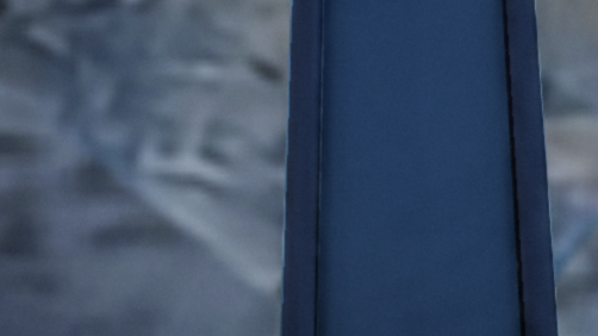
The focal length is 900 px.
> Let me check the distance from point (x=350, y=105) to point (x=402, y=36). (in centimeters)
1.0 cm.
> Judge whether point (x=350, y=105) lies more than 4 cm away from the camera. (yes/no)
Yes.
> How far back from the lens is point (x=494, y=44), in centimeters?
9.3 cm.
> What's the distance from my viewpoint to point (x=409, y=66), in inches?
3.6 in.
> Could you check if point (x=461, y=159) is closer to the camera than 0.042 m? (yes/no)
No.
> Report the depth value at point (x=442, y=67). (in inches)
3.6 in.
